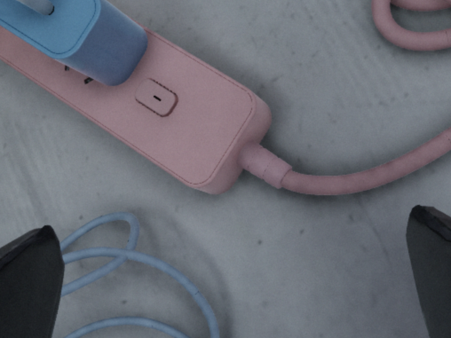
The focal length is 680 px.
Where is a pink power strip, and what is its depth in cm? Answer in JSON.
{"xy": [209, 113], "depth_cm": 26.1}
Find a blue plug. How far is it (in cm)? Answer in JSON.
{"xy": [91, 39], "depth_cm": 23.6}
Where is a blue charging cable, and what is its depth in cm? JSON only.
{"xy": [136, 255], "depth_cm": 24.8}
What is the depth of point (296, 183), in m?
0.262
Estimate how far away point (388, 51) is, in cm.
27.9
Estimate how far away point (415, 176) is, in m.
0.266
